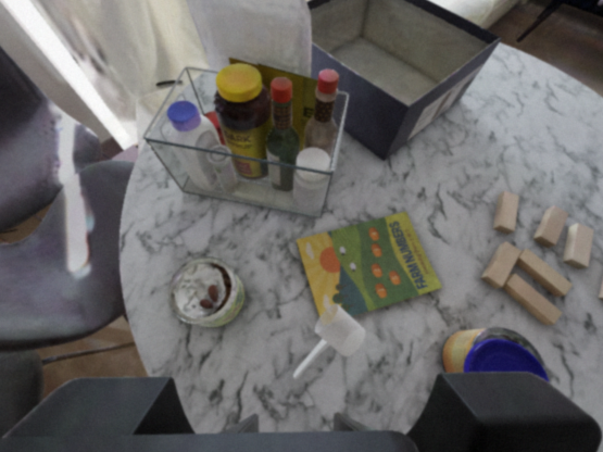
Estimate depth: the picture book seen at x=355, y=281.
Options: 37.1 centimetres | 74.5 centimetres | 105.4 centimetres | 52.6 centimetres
37.1 centimetres
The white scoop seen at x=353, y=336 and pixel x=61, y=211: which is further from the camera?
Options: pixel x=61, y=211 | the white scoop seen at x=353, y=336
pixel x=61, y=211
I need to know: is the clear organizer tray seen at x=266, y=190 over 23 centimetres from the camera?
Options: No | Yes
Yes
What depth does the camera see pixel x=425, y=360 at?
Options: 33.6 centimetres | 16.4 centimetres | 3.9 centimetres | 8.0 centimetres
33.6 centimetres
